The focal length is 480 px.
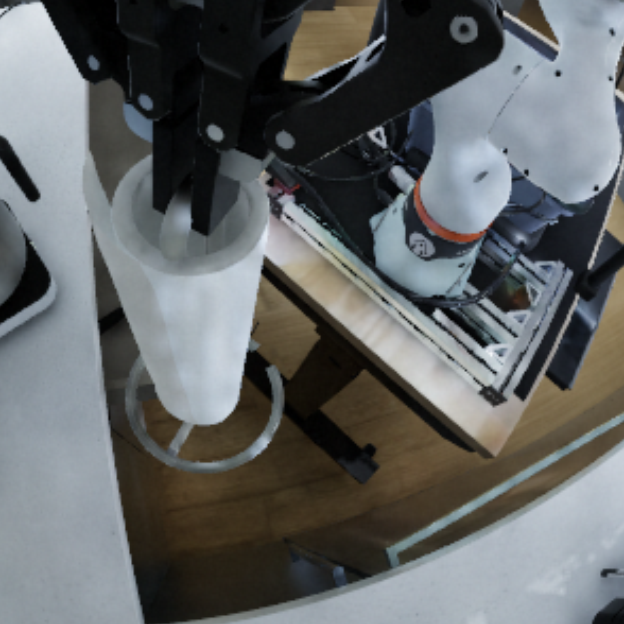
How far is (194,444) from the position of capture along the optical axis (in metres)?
1.36

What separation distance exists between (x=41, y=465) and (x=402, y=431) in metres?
1.22

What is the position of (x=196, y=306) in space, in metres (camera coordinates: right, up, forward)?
(-0.042, 0.001, 0.170)

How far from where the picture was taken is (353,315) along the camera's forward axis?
2.396ft

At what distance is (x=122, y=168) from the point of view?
31.24 inches

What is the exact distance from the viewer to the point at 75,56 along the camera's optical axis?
0.10 metres

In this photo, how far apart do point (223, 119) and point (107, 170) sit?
2.610ft

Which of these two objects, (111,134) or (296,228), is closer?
(296,228)

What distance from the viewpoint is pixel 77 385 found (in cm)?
49.1

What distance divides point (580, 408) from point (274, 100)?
1923mm

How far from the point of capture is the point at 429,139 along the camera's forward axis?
0.78 m

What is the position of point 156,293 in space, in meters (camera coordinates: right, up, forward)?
(-0.056, 0.005, 0.165)

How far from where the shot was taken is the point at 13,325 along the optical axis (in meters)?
0.48

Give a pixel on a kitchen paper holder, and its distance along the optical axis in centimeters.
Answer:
(279,400), 42.5 centimeters

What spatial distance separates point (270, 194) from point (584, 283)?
60.6cm

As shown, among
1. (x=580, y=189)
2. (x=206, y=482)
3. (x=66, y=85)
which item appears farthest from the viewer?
(x=206, y=482)

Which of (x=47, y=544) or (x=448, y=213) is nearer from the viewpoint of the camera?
(x=47, y=544)

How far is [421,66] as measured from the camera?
78mm
